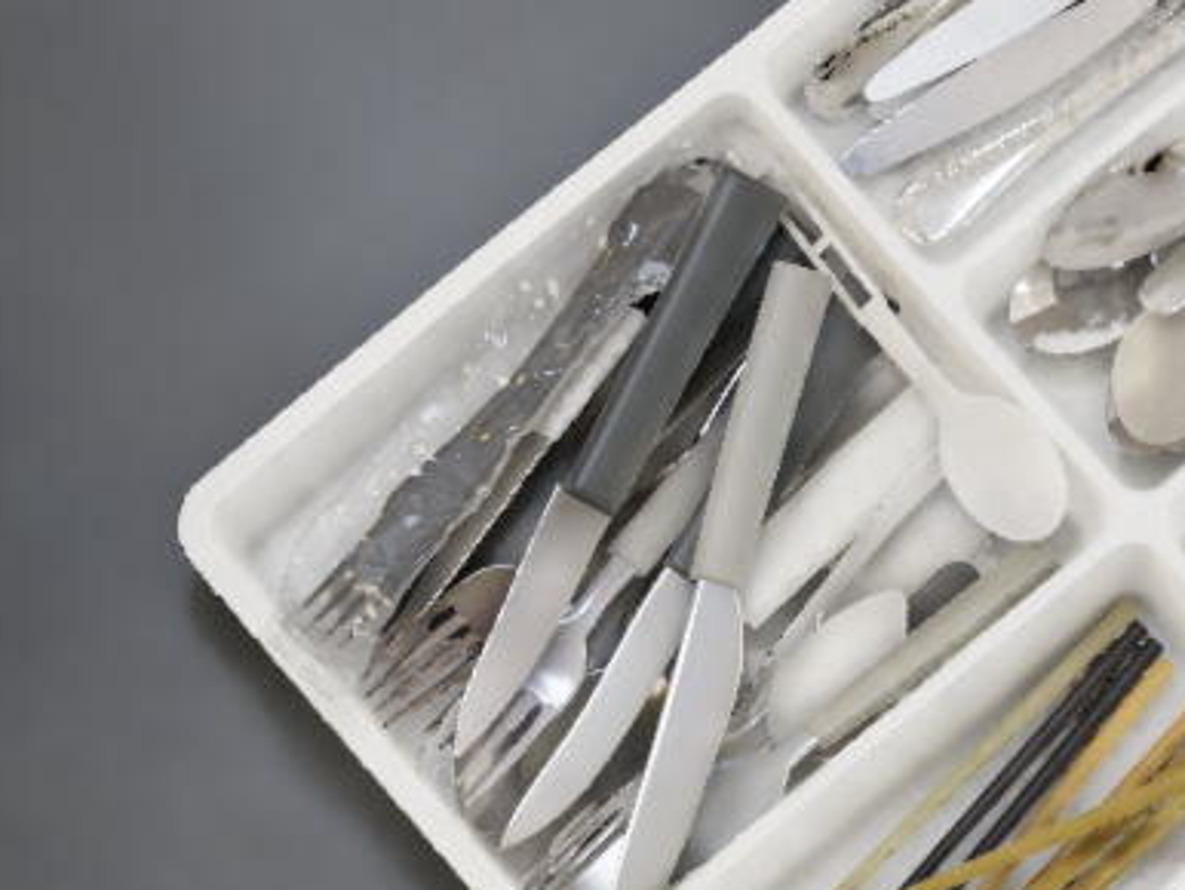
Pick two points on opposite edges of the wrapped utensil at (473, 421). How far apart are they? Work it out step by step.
True size ~ 21.4 cm
Opposite edges: (287, 662), (705, 123)
Apparent size = sqrt((705 - 287)**2 + (662 - 123)**2) = 682 px
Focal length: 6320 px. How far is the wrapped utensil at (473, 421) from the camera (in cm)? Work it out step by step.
Distance = focal length * true size / apparent size = 6320 * 21.4 / 682 = 198.3 cm
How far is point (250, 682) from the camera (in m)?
1.913
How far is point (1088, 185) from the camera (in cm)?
190.7
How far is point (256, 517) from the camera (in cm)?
190.9
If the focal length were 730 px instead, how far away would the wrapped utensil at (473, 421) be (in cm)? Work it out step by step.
Distance = focal length * true size / apparent size = 730 * 21.4 / 682 = 22.9 cm
